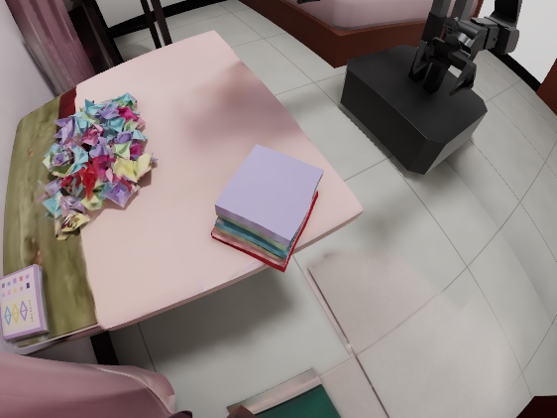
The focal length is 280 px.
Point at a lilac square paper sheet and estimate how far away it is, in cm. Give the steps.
Location: (285, 198)
Edges: (237, 171), (309, 206)
Apparent span = sqrt((309 - 237)^2 + (206 - 171)^2) = 80 px
Real span ≈ 13.2 cm
Distance from the camera = focal length * real span / apparent span = 280 * 13.2 / 80 = 46.2 cm
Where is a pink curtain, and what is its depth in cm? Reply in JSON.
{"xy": [40, 10], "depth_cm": 82.8}
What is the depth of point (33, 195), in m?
0.572
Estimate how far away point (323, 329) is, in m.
0.791
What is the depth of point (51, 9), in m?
0.868
